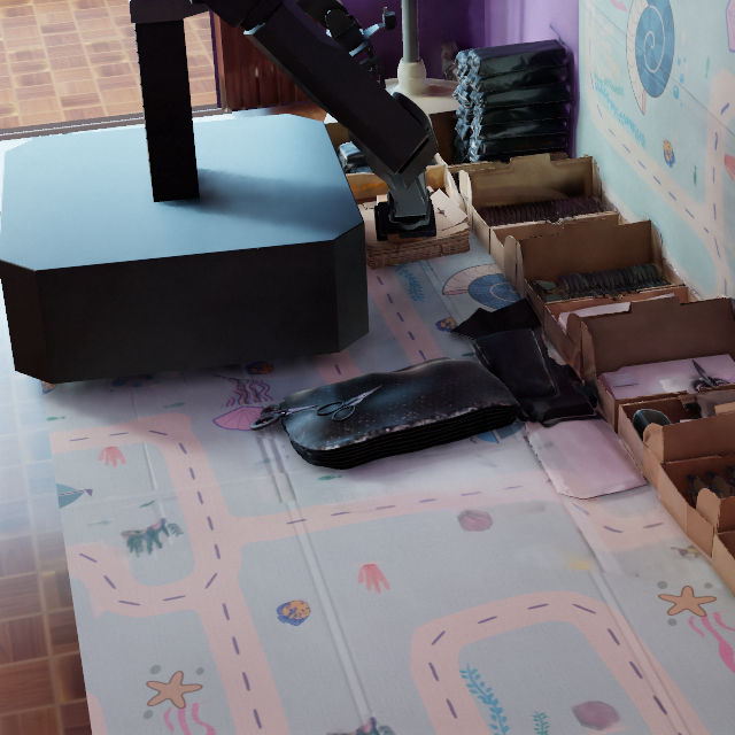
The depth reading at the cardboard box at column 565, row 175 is 3.4 metres.
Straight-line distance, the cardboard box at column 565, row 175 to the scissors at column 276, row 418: 1.0 metres.
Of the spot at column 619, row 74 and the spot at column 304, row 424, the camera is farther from the spot at column 619, row 74.
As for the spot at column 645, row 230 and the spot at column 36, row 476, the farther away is the spot at column 645, row 230.
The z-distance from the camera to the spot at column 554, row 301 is 3.0 metres.
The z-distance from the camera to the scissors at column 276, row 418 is 2.7 metres.
